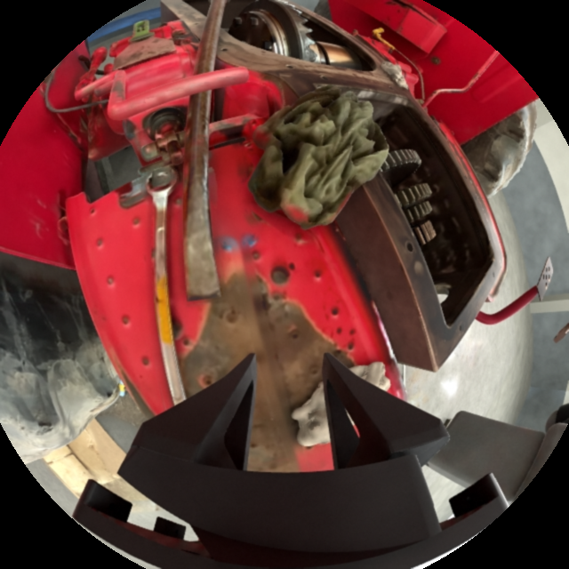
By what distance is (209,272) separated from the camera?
17.5cm

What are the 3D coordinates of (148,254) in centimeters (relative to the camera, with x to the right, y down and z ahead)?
(-12.4, -2.7, 17.1)

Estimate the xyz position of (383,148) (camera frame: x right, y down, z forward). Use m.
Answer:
(0.089, -0.121, 0.155)

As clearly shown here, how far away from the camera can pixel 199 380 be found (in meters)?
0.172

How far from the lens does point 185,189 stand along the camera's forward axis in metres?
0.155

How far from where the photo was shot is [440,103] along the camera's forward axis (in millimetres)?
349

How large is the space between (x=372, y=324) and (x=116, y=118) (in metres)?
0.283

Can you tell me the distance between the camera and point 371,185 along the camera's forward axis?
170mm

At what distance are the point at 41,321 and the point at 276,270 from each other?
0.328 metres

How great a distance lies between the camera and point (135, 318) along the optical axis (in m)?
0.162

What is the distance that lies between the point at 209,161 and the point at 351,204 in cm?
15.2

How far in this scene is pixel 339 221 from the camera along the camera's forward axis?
22.2 centimetres

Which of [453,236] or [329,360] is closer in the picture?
[329,360]

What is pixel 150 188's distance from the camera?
0.167 metres

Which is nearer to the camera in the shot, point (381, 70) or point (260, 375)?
point (260, 375)

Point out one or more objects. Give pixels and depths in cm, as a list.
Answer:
- combination spanner [172,361]: 15.9 cm
- red bent lever [186,87]: 7.8 cm
- pry bar [193,234]: 16.3 cm
- green rag [300,177]: 15.5 cm
- long red lever [429,100]: 25.0 cm
- perforated foot pedal [496,316]: 36.2 cm

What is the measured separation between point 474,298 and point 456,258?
0.168m
